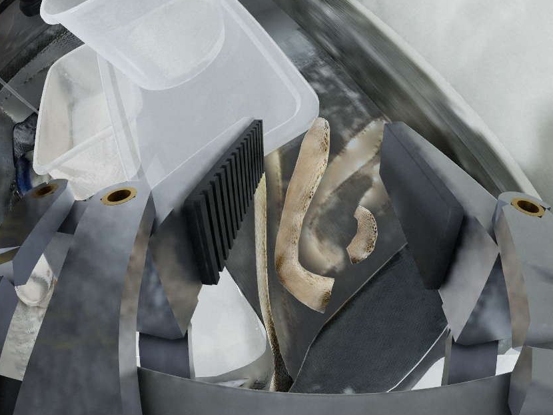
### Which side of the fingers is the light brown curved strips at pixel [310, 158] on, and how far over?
left 0.6 cm

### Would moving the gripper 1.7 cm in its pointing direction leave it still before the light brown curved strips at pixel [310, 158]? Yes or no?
yes

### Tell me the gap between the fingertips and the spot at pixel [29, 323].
38.7 cm

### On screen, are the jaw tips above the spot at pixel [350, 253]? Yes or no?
yes

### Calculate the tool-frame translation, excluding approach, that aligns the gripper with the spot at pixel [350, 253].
right 1.4 cm and down 5.5 cm

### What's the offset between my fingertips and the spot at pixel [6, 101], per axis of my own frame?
left 42.1 cm, up 3.2 cm and forward 15.0 cm

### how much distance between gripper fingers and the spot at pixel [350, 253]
5.7 cm

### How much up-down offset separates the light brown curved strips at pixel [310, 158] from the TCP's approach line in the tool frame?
down 1.8 cm

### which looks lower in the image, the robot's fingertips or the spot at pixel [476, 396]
the spot at pixel [476, 396]

